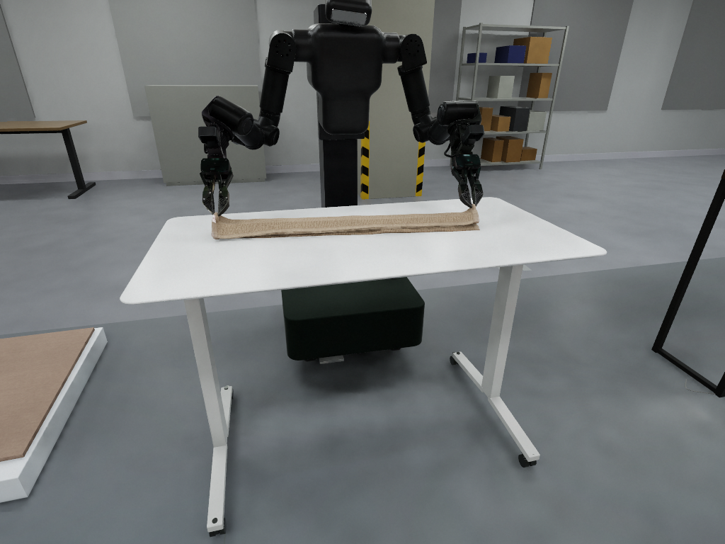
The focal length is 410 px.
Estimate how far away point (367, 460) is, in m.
1.437
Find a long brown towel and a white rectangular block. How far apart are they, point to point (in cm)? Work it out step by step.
Long brown towel: pixel (457, 220), depth ~ 125.4 cm
White rectangular block: pixel (12, 481), depth ~ 126.4 cm
Offset in the image plane ~ 157.3 cm
Depth offset = 126.4 - 125.4 = 1.0 cm
Distance = sqrt(offset in the image plane**2 + depth offset**2) = sqrt(157.3**2 + 1.0**2) = 157.3 cm
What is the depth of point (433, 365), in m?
1.916
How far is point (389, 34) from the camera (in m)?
1.471
